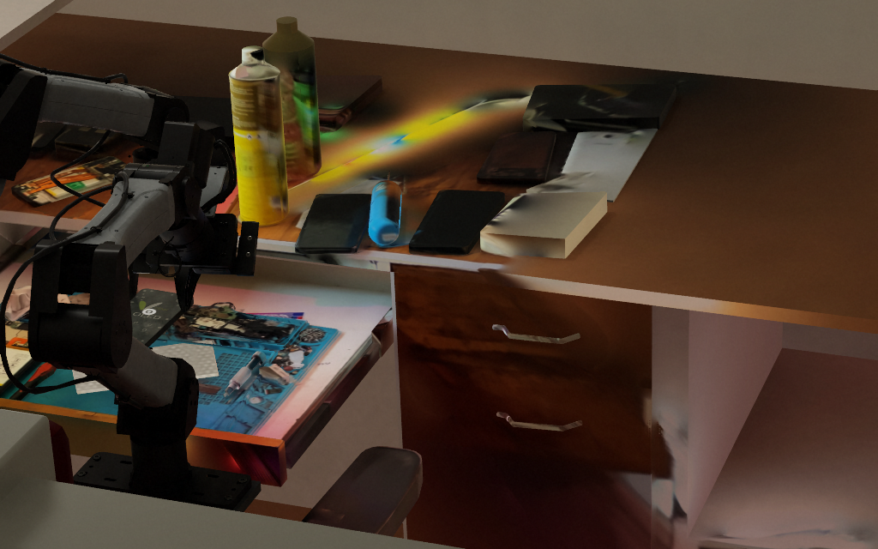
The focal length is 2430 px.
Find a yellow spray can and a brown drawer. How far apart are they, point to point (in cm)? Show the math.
Yellow spray can: pixel (265, 101), depth: about 313.1 cm
Brown drawer: pixel (562, 321), depth: about 305.2 cm
Offset in the image plane: about 47.2 cm
Depth offset = 313.1 - 305.2 = 7.9 cm
Total distance = sqrt(offset in the image plane^2 + depth offset^2) = sqrt(47.2^2 + 7.9^2) = 47.9 cm
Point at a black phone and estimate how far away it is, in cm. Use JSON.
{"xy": [346, 227], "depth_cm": 316.8}
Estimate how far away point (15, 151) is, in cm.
280.3
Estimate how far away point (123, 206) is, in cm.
257.9
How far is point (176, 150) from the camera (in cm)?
273.7
